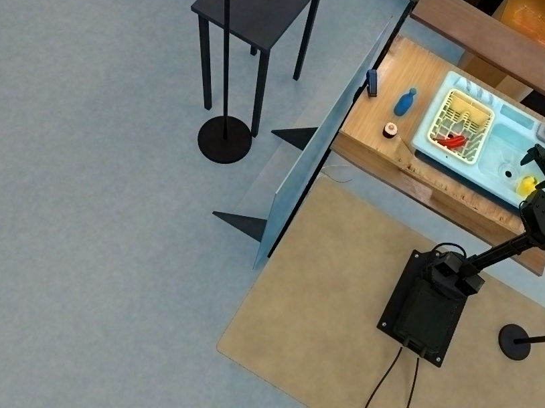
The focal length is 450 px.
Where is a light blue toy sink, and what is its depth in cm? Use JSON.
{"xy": [511, 126], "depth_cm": 115.5}
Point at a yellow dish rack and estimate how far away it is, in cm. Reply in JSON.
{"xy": [480, 117], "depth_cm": 115.7}
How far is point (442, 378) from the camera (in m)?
0.959
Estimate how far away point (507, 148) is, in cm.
119.4
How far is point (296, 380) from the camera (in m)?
0.900
